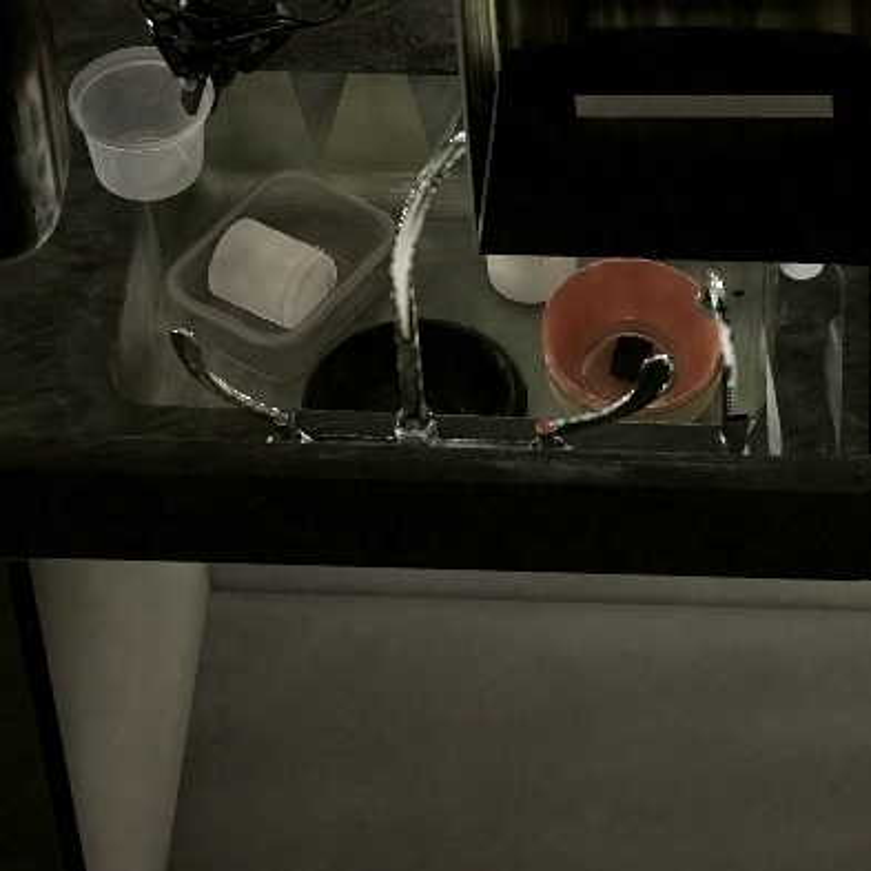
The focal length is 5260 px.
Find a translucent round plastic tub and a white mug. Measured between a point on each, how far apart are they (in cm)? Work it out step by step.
Translucent round plastic tub: pixel (140, 136), depth ≈ 430.0 cm
White mug: pixel (289, 295), depth ≈ 435.6 cm
Difference across the image ≈ 17.4 cm
Depth difference = 435.6 − 430.0 = 5.6 cm
Distance = √(difference across the image² + depth difference²) = √(17.4² + 5.6²) = 18.3 cm
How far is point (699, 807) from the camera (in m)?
4.828
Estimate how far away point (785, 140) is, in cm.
387.0
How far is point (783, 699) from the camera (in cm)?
491.0
